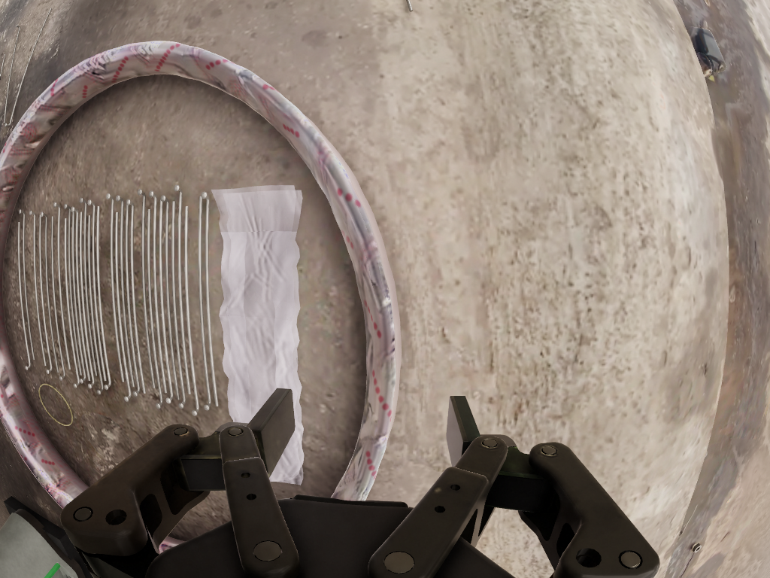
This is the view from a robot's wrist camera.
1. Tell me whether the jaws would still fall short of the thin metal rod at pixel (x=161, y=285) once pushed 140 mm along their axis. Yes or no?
No
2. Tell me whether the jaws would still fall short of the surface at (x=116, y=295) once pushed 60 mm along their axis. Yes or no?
Yes
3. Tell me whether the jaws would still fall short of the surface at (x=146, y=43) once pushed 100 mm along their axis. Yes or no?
No
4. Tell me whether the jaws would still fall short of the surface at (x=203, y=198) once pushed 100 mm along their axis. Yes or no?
No
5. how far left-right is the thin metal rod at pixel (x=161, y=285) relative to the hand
Close to 6.7 in left.
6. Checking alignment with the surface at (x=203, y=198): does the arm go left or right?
Left, no doubt.
